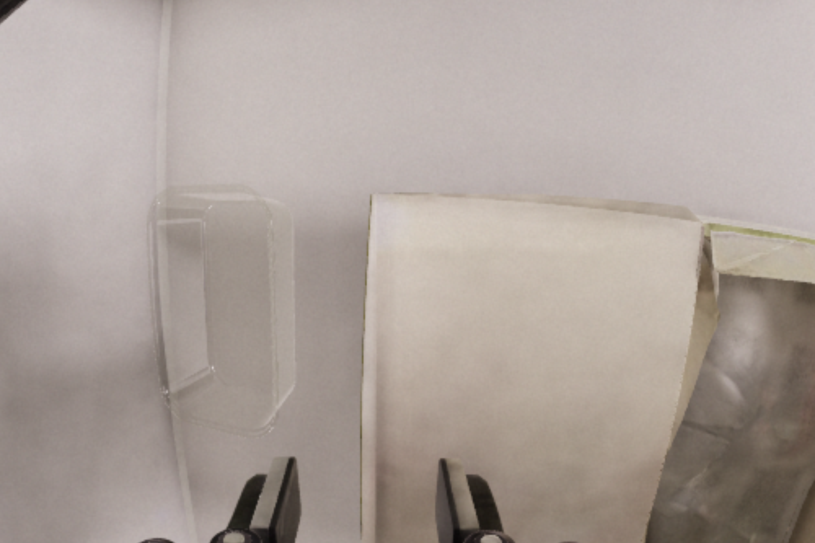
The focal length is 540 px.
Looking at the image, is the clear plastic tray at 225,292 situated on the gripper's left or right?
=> Left
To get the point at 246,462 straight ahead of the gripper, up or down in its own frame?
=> Down
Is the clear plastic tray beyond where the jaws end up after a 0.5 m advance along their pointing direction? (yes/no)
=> No
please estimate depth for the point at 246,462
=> 0.466 m
